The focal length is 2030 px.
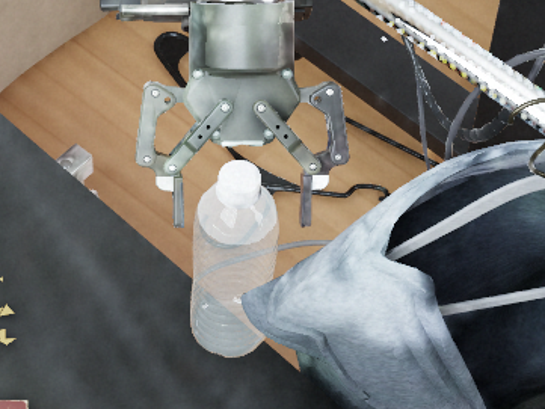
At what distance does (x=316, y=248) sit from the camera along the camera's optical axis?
217.8 centimetres

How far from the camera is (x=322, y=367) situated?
1.56 m

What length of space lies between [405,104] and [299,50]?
0.469ft

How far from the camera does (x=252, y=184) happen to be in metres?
1.41

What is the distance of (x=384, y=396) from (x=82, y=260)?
308 millimetres

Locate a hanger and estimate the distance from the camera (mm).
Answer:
(532, 181), 1259 mm

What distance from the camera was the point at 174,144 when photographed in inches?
88.58

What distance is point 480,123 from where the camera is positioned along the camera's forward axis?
6.867 ft

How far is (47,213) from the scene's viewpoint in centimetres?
163.4

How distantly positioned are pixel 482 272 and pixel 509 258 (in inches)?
0.88

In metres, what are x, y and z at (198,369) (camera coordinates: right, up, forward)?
(-0.057, -0.126, 1.556)

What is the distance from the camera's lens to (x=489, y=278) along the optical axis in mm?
1495

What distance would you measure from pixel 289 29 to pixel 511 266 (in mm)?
240

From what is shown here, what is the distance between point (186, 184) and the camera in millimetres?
2218

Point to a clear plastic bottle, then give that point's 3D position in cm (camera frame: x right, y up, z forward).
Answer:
(243, 246), at (-2.0, -3.0, 143.8)

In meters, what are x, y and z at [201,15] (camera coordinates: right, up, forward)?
(-0.050, 0.132, 1.425)
